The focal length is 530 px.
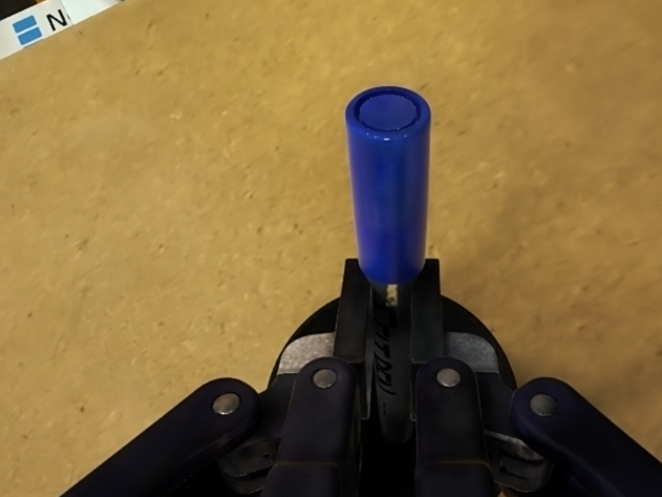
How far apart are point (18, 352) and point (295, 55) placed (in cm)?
21.9

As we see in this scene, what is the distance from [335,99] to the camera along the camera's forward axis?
0.309 meters

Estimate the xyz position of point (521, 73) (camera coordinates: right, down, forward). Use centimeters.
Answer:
(11.1, -10.2, 29.5)

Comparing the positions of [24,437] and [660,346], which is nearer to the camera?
[660,346]

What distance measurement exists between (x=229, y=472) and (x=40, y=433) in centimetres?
23.2

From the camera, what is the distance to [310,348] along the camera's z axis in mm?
122

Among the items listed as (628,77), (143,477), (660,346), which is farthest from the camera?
(628,77)

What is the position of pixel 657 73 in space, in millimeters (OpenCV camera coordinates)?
(188, -101, 283)

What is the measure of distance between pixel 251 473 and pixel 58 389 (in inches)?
8.93

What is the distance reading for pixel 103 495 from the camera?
93 mm

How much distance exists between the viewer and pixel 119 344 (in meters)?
0.300

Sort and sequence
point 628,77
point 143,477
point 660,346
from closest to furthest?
point 143,477
point 660,346
point 628,77

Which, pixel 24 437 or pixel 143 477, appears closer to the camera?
pixel 143 477

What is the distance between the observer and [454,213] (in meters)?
0.286

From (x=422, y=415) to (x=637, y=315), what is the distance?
218mm

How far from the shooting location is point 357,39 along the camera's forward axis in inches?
12.37

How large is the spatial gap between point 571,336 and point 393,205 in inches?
7.95

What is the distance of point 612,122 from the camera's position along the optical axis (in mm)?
282

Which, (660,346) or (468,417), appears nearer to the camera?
(468,417)

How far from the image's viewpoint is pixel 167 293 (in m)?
0.301

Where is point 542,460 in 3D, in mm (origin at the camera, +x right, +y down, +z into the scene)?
(41, 41, 99)

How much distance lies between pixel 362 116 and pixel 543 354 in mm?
212

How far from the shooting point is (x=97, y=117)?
1.075 feet
